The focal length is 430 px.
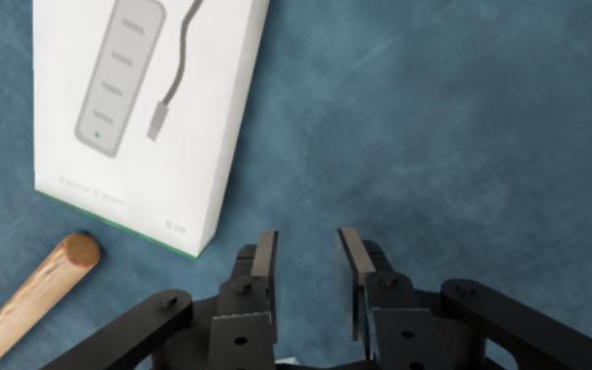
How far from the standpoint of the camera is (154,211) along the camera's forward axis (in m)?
0.234

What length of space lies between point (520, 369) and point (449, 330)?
0.060 feet

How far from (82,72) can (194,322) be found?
162 millimetres

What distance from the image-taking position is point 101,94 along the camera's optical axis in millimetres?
214

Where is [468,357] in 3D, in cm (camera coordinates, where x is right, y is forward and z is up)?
(4.2, 10.6, -4.2)

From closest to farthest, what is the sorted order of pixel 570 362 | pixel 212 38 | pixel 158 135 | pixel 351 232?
pixel 570 362 → pixel 351 232 → pixel 212 38 → pixel 158 135

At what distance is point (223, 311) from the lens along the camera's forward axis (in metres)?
0.102

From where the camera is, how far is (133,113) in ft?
0.702

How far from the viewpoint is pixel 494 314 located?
3.82 inches

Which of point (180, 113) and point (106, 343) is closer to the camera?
point (106, 343)

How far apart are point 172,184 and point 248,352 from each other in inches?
6.24

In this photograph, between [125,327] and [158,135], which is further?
[158,135]

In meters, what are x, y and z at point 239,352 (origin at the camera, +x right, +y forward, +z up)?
(-0.010, 0.079, -0.031)

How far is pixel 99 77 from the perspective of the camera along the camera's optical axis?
211 mm

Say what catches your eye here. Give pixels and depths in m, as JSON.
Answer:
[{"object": "brown wooden stick", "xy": [70, 264], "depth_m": 0.269}]

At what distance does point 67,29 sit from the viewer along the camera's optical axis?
20.5 centimetres

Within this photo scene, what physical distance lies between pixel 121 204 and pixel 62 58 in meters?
0.081

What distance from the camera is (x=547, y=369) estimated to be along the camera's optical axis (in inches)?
3.32
